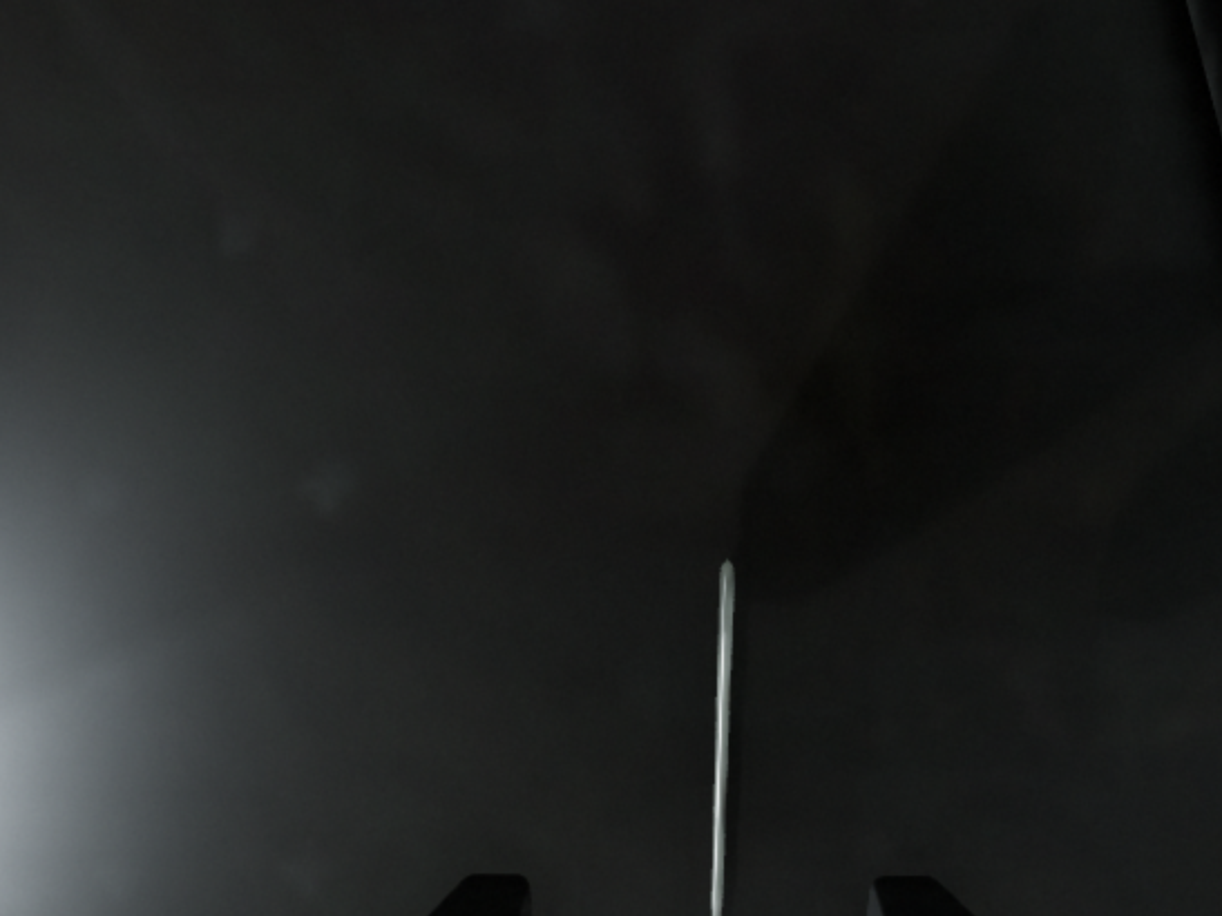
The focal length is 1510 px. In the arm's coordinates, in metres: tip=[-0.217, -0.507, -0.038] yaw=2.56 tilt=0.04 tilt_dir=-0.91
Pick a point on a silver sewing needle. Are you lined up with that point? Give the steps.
Silver sewing needle: pixel (724, 604)
Spot straight below the gripper: (704, 732)
Error right in the image ≈ 0.001 m
Error up in the image ≈ 0.013 m
Image right, in the arm's axes = (cos(yaw), sin(yaw)) = (cos(2.56), sin(2.56)) = (-0.836, 0.549)
Image up, in the arm's axes = (-sin(yaw), cos(yaw)) = (-0.549, -0.836)
Move = error right * image right + error up * image up = 0.001 * (-0.836, 0.549) + 0.013 * (-0.549, -0.836) = (-0.008, -0.010) m
Target = tip + move = (-0.217, -0.507) + (-0.008, -0.010) = (-0.225, -0.517) m
Distance to move = sqrt((-0.008)^2 + (-0.010)^2) = 0.013 m
Lined up (within 0.02 m)? 0.013 < 0.02, so yes
